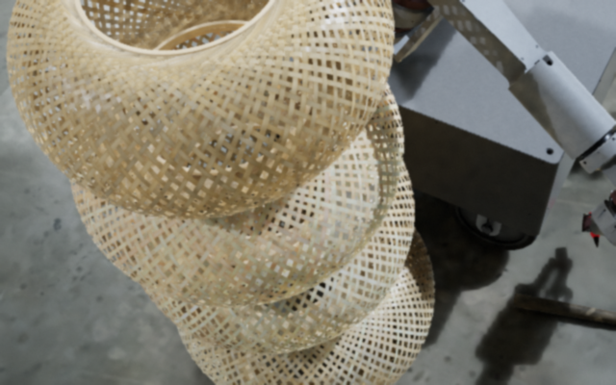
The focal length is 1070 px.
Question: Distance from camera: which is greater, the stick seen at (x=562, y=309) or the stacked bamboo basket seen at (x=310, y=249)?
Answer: My answer is the stick.

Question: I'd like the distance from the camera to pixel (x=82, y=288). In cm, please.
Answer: It's roughly 193 cm from the lens.

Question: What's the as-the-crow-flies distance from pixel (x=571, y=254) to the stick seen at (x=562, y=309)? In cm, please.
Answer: Somewhere around 13 cm.

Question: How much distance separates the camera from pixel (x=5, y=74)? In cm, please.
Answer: The depth is 224 cm.

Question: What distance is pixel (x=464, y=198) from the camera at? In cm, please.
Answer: 175 cm from the camera.

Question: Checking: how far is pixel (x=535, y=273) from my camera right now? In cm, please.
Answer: I'd say 193 cm.

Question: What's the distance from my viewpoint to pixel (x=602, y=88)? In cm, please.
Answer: About 177 cm.

